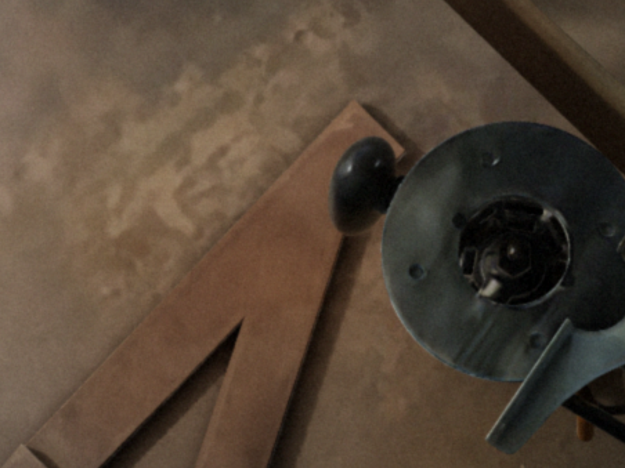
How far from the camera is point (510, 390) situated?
1613mm

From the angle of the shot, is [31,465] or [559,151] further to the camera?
[31,465]

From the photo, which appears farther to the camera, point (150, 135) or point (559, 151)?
point (150, 135)

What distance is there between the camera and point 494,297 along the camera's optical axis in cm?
143.3

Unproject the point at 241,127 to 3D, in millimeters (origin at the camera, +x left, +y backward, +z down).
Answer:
(52, -1660, -78)

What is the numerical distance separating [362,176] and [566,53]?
30.5cm

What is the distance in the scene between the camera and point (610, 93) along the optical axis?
1.690m

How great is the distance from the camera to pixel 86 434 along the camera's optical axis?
1.624 m

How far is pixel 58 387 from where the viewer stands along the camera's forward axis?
1643 millimetres

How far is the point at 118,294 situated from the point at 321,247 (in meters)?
0.153

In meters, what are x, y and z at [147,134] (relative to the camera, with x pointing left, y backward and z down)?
(0.121, -1.666, -0.073)

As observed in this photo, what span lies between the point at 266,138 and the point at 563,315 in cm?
36.6

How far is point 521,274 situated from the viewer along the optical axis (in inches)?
55.45

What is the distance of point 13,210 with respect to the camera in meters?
1.666

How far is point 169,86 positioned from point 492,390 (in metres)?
0.326

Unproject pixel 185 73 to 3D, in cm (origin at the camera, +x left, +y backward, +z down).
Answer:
(9.3, -167.0, -11.8)

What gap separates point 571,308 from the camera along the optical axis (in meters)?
1.365

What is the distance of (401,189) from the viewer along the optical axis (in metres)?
1.386

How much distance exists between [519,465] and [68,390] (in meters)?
0.330

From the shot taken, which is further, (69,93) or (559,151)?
(69,93)
